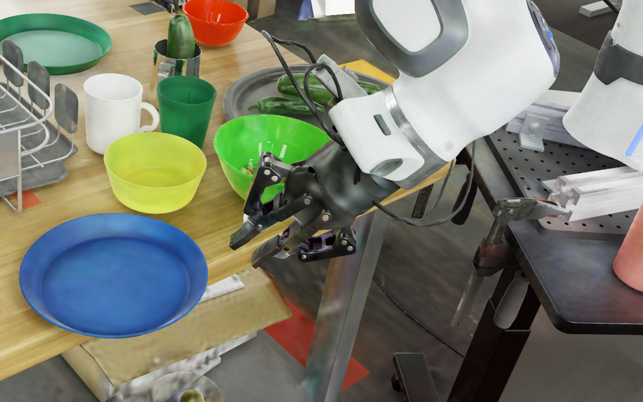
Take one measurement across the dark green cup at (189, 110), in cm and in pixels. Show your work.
Actual size ≈ 6.8 cm
Edges: (158, 102), (210, 116)
Size in pixels = √((210 − 158)² + (116 − 102)²) = 54 px
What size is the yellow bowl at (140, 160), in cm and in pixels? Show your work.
Actual size ≈ 11.6 cm
Edges: (107, 172), (203, 172)
Size in pixels = 203 − 107 = 96 px
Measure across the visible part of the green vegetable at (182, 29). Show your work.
Actual size ≈ 3.4 cm
Edges: (168, 29), (192, 30)
Size in pixels = √((192 − 168)² + (30 − 29)²) = 24 px
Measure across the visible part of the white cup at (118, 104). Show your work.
Actual size ≈ 8.1 cm
Edges: (85, 121), (142, 93)
Size in pixels = √((142 − 85)² + (121 − 93)²) = 64 px
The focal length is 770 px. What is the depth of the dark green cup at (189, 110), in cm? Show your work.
Distance from the camera = focal length × actual size ÷ size in pixels = 770 × 6.8 ÷ 54 = 97.0 cm
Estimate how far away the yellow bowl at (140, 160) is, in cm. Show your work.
Distance from the camera = focal length × actual size ÷ size in pixels = 770 × 11.6 ÷ 96 = 93.0 cm
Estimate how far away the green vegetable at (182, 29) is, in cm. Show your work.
Distance from the camera = focal length × actual size ÷ size in pixels = 770 × 3.4 ÷ 24 = 109.1 cm
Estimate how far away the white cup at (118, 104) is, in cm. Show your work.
Distance from the camera = focal length × actual size ÷ size in pixels = 770 × 8.1 ÷ 64 = 97.5 cm
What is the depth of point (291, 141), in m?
1.006
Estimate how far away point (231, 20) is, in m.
1.330
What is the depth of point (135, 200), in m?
0.876
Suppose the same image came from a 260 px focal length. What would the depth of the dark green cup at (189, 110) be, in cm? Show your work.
Distance from the camera = focal length × actual size ÷ size in pixels = 260 × 6.8 ÷ 54 = 32.7 cm
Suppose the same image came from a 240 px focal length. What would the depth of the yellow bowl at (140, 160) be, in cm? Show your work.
Distance from the camera = focal length × actual size ÷ size in pixels = 240 × 11.6 ÷ 96 = 29.0 cm
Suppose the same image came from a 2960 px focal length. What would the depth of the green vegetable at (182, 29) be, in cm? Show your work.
Distance from the camera = focal length × actual size ÷ size in pixels = 2960 × 3.4 ÷ 24 = 419.3 cm
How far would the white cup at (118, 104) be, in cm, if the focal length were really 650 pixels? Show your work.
Distance from the camera = focal length × actual size ÷ size in pixels = 650 × 8.1 ÷ 64 = 82.3 cm
